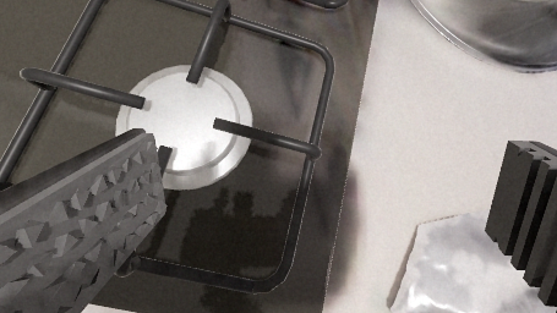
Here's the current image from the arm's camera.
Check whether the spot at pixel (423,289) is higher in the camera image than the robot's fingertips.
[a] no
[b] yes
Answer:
a
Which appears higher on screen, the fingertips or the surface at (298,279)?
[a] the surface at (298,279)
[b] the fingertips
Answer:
b
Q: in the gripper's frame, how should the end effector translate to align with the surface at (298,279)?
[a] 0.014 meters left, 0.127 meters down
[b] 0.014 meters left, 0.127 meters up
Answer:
a
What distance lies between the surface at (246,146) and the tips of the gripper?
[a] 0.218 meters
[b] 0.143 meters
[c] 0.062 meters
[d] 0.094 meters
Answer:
b
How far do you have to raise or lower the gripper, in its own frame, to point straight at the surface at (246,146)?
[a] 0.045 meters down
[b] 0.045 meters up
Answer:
a
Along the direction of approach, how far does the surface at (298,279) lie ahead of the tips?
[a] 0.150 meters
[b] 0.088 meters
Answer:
b
